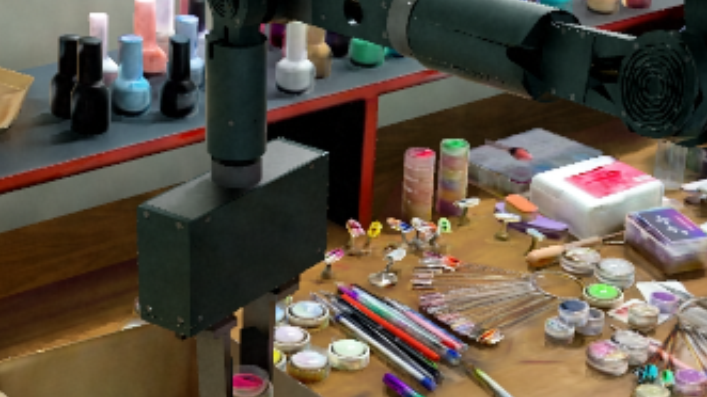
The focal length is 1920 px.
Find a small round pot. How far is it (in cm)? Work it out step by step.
Location: (312, 357)
Endpoints: (288, 357), (328, 357)
Apparent size = 328 − 288 = 40 px
Physical size ≈ 3.5 cm
Distance from the camera = focal length × physical size / apparent size = 1920 × 3.5 / 40 = 168.0 cm
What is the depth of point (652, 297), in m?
1.79
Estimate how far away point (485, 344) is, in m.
1.71
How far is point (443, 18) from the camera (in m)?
1.10
